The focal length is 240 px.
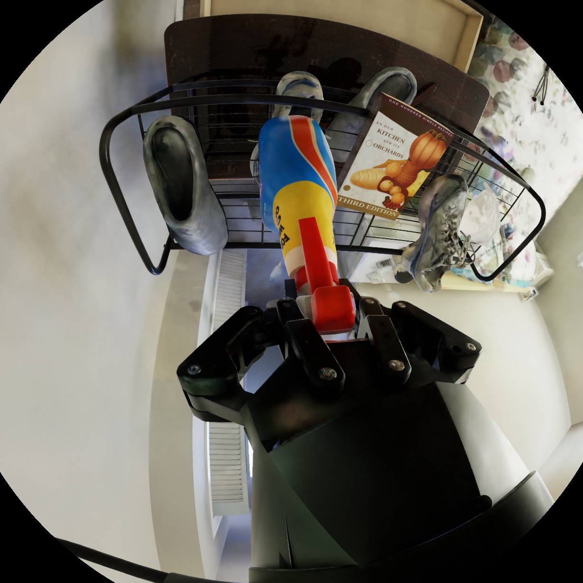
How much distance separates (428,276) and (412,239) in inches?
32.16

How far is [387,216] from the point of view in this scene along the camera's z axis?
38.8cm

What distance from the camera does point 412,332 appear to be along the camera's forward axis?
0.402ft

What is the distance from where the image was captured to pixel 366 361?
0.282 feet

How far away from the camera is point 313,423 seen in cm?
6.2

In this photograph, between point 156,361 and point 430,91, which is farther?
point 156,361

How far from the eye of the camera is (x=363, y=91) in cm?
30.0

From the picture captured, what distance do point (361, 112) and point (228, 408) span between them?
35.1cm

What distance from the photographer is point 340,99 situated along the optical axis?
452 millimetres

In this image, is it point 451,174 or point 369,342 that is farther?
point 451,174

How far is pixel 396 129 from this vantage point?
0.24 metres

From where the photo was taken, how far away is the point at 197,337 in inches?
42.56

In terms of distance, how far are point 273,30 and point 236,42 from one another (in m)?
0.09

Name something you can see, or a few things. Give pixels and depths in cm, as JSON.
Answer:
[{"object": "gray sneaker", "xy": [438, 219], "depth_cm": 35.6}, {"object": "gray slipper", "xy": [179, 207], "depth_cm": 34.1}, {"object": "black metal shoe rack", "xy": [123, 115], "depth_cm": 18.4}, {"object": "book", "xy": [403, 155], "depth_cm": 27.8}]

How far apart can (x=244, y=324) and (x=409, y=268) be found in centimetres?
48.6

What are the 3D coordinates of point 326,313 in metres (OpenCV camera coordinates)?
(0.014, 0.009, 0.096)

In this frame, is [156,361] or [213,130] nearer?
[213,130]

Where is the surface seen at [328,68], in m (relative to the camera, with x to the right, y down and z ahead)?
(0.091, -0.532, 0.379)
